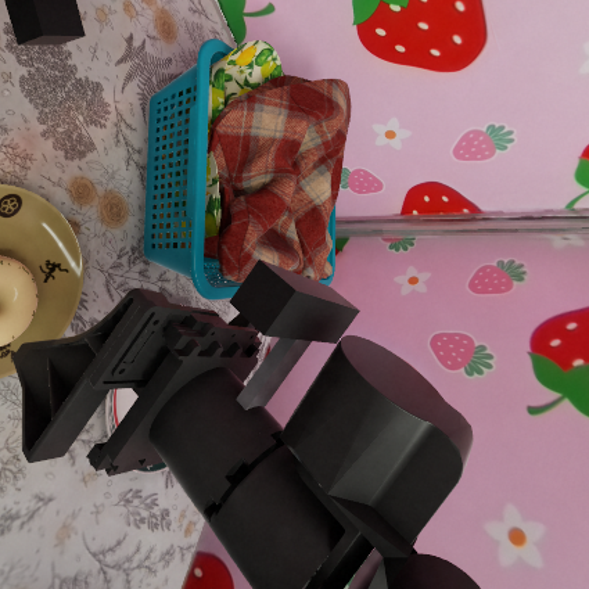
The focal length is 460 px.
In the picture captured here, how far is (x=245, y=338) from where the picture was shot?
286 mm

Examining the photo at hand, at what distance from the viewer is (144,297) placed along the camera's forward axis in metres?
0.23

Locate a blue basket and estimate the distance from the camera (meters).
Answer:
[196, 265], 0.434 meters

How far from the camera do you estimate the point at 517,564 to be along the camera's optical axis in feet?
1.88

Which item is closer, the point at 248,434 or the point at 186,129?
the point at 248,434

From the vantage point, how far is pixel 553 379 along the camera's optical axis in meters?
0.66

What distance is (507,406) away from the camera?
66.2 centimetres

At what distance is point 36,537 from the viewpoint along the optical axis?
1.435 feet

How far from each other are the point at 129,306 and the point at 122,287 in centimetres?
28.0

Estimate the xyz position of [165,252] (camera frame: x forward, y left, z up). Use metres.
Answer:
(0.481, 0.136, 0.048)

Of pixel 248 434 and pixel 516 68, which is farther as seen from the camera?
pixel 516 68

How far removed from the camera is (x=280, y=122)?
0.45 m

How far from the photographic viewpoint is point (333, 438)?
0.20 m

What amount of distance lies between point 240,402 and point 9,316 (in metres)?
0.21

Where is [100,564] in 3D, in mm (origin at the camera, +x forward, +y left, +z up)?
(506, 194, -260)

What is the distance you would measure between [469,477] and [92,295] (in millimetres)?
506

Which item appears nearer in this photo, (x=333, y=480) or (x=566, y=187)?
(x=333, y=480)

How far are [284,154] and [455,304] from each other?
1.443 feet
